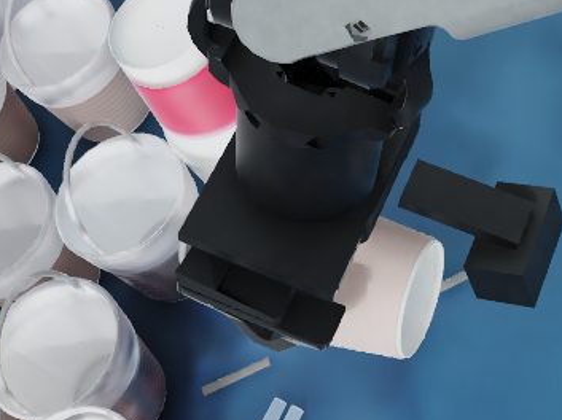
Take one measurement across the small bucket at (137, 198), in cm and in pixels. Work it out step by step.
Physical size ≈ 7.6 cm
Edge pixels: (118, 278), (134, 133)
Size in the image = √((134 - 118)² + (278 - 133)²) = 146 px
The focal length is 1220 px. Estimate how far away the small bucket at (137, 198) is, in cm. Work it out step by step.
Distance = focal length · physical size / size in the image = 1220 · 7.6 / 146 = 63.5 cm
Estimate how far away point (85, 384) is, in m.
0.659
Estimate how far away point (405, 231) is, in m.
0.536
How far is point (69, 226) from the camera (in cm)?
63.7
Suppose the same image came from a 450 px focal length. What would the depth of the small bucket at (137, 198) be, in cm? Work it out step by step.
Distance = focal length · physical size / size in the image = 450 · 7.6 / 146 = 23.4 cm
